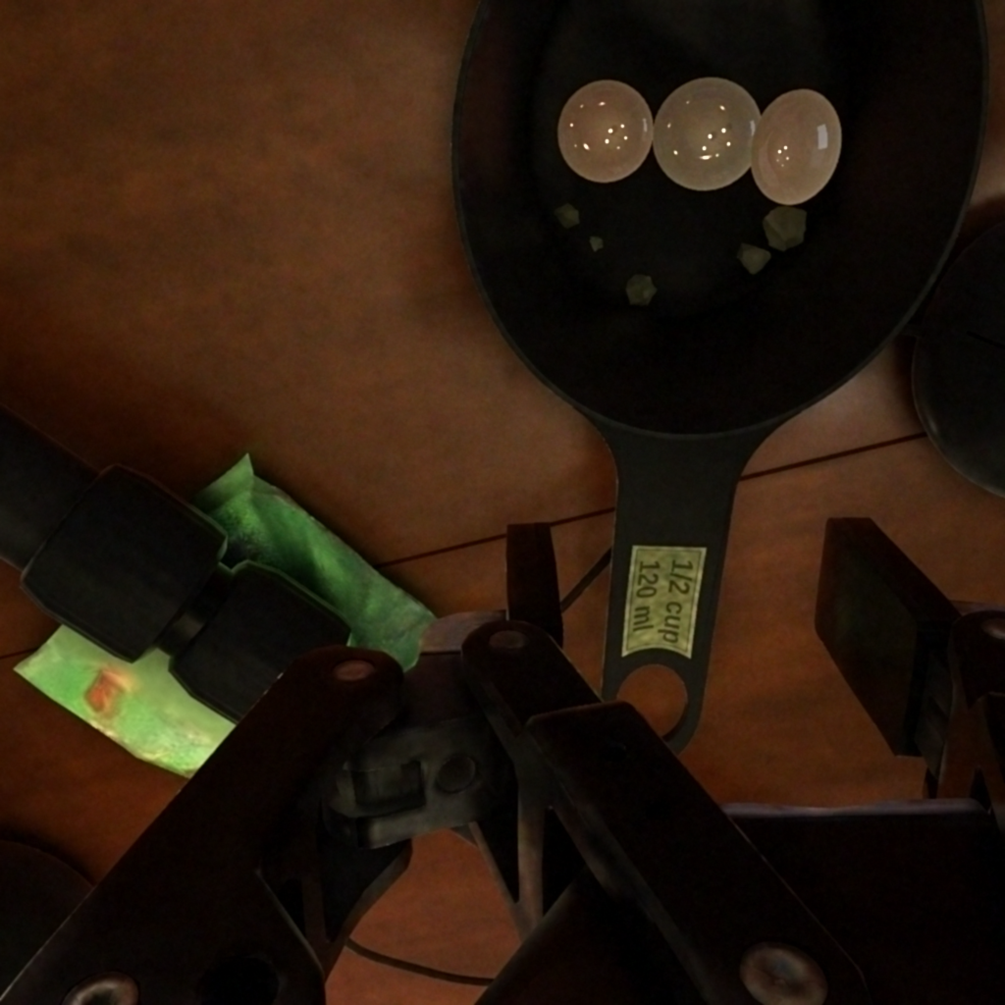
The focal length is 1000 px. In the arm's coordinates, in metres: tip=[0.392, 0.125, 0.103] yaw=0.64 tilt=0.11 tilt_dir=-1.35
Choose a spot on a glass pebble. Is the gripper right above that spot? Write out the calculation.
Glass pebble: pixel (778, 142)
Spot straight below the gripper: (668, 526)
Offset right in the picture ≈ 0.018 m
Offset up in the picture ≈ 0.064 m
Picture right, in the arm's axes = (cos(yaw), sin(yaw)) = (cos(0.64), sin(0.64)) = (0.802, 0.597)
Picture up, in the arm's axes = (-sin(yaw), cos(yaw)) = (-0.597, 0.802)
Move = offset right × picture right + offset up × picture up = 0.018 × (0.802, 0.597) + 0.064 × (-0.597, 0.802) = (-0.024, 0.062) m
Goal = tip + move = (0.392, 0.125) + (-0.024, 0.062) = (0.368, 0.187) m
Distance to move = √((-0.024)² + 0.062²) = 0.066 m
Lined up (within 0.02 m)? 0.066 ≥ 0.02, so no
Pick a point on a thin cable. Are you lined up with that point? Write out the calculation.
Thin cable: pixel (357, 948)
Spot straight below the gripper: (668, 526)
Offset right in the picture ≈ -0.066 m
Offset up in the picture ≈ -0.114 m
Picture right, in the arm's axes = (cos(yaw), sin(yaw)) = (cos(0.64), sin(0.64)) = (0.802, 0.597)
Picture up, in the arm's axes = (-sin(yaw), cos(yaw)) = (-0.597, 0.802)
Move = offset right × picture right + offset up × picture up = -0.066 × (0.802, 0.597) + (-0.114) × (-0.597, 0.802) = (0.015, -0.131) m
Goal = tip + move = (0.392, 0.125) + (0.015, -0.131) = (0.407, -0.006) m
Distance to move = √(0.015² + (-0.131)²) = 0.132 m
Lined up (within 0.02 m)? 0.132 ≥ 0.02, so no
